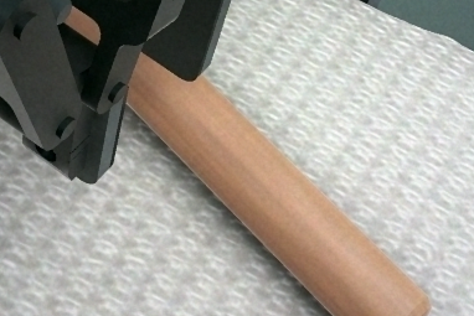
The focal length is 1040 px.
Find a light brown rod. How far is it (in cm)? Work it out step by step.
Pixel: (374, 309)
Edge pixels: (244, 225), (300, 169)
Size in the image = sqrt((300 - 244)^2 + (225 - 169)^2) = 79 px
Real size: about 2.5 cm
Depth = focal length * real size / size in the image = 1040 * 2.5 / 79 = 32.9 cm
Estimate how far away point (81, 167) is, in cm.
25.2
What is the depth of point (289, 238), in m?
0.32
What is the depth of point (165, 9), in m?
0.20
